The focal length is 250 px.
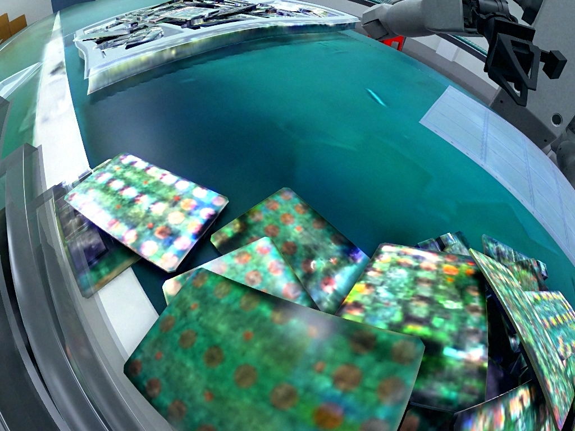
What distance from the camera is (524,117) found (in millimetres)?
375

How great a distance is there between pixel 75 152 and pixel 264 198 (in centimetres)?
12.3

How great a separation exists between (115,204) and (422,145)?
184 millimetres

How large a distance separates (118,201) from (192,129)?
65 mm

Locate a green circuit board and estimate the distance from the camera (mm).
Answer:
(516, 299), 55 mm

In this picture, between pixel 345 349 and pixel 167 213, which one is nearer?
pixel 345 349

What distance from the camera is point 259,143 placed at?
0.13 meters

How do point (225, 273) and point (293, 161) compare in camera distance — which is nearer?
point (225, 273)

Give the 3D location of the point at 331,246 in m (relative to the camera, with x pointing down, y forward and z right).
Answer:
(0.012, 0.094, 0.017)

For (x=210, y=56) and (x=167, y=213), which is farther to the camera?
(x=210, y=56)

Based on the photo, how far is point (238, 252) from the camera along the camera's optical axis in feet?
0.27

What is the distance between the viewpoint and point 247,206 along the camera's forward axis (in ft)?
0.34

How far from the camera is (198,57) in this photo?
0.655 ft

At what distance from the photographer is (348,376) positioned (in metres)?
0.04

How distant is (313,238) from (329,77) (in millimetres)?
168

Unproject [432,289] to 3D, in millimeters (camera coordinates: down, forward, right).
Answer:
(22, 66, 44)

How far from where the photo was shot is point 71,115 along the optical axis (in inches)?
5.27

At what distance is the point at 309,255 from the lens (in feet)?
0.30
